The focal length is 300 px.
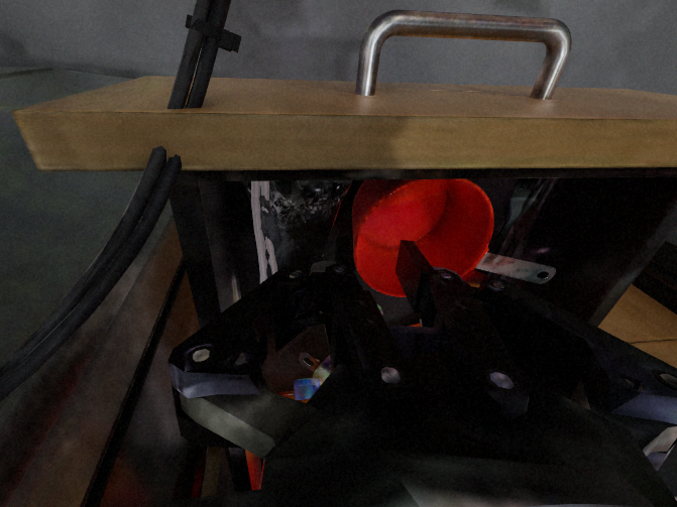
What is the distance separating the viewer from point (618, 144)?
126mm

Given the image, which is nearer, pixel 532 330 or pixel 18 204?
pixel 532 330

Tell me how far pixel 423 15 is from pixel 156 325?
247 mm

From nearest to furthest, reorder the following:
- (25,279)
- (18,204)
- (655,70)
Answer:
(25,279) → (18,204) → (655,70)

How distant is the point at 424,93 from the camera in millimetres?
157

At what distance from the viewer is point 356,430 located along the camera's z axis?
68 millimetres

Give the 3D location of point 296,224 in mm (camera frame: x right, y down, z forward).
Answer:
(-32, -22, 203)

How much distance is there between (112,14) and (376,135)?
90.8 cm

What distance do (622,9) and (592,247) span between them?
1074mm

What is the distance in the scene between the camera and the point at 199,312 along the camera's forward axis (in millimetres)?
166

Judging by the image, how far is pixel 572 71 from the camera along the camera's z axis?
91.3 cm

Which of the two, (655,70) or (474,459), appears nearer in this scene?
(474,459)

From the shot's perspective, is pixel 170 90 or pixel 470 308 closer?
pixel 470 308

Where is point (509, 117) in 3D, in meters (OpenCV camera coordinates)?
(0.059, -0.050, 0.110)

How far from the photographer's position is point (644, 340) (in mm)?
477

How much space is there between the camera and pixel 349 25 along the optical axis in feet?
2.373

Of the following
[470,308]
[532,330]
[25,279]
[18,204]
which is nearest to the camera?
[470,308]

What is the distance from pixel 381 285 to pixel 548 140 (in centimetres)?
12.6

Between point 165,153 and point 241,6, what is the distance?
81.6 cm

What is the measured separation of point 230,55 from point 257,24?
101 mm

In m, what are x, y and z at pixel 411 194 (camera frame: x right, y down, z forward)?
(0.049, -0.046, 0.224)

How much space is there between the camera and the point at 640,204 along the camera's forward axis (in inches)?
7.83

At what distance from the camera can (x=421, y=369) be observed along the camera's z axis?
0.277 ft
